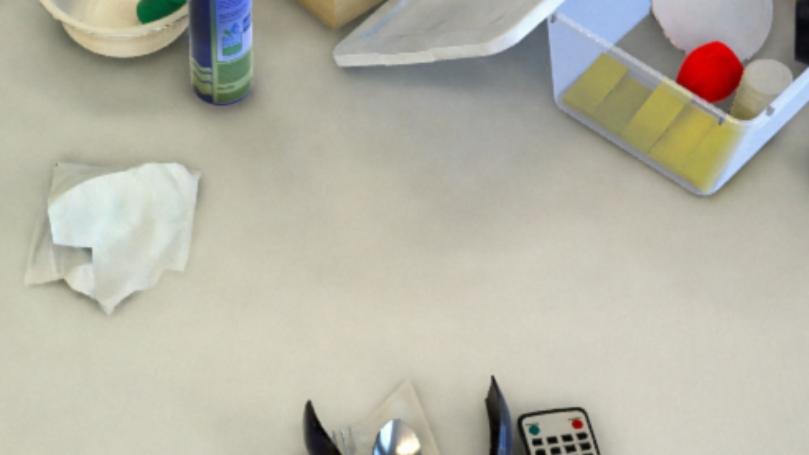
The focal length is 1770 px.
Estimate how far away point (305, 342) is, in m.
1.301
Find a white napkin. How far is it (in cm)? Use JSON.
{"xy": [109, 213], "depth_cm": 135.8}
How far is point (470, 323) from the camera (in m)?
1.303
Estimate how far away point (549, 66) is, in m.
1.443
